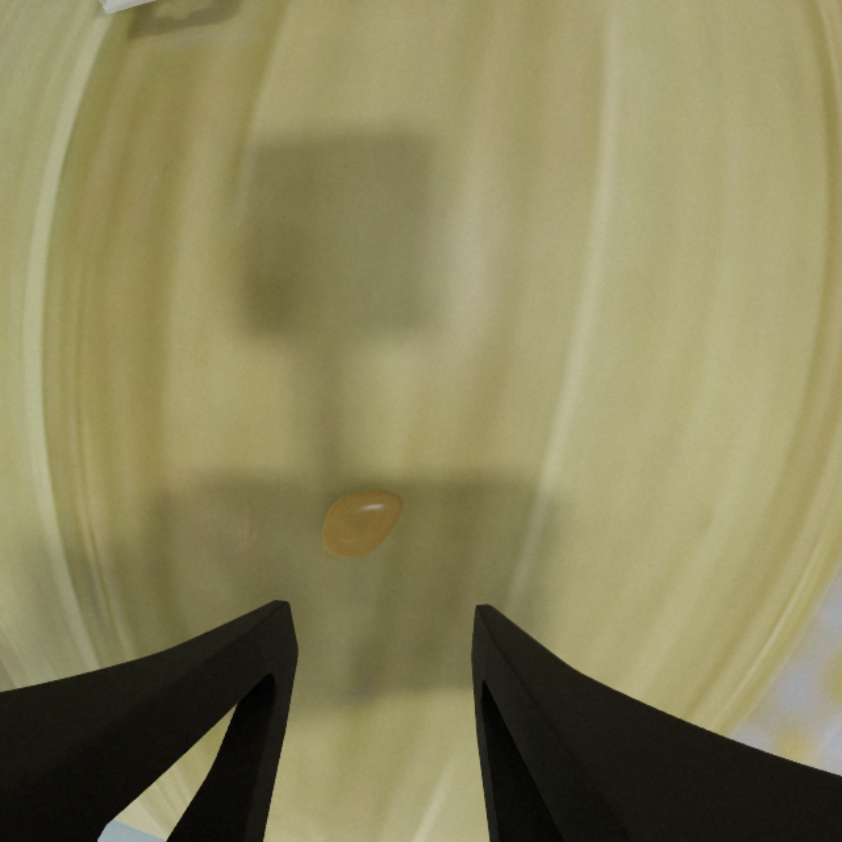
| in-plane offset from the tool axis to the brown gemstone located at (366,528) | left 5 millimeters, up 13 millimeters |
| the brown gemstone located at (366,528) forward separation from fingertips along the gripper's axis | 20 millimeters |
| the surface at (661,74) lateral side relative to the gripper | right |
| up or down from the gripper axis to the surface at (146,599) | down |
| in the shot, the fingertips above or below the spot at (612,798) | above |
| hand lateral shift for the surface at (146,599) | left 75 millimeters |
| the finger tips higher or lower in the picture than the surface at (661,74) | lower |
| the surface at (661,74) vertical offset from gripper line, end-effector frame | up 127 millimeters |
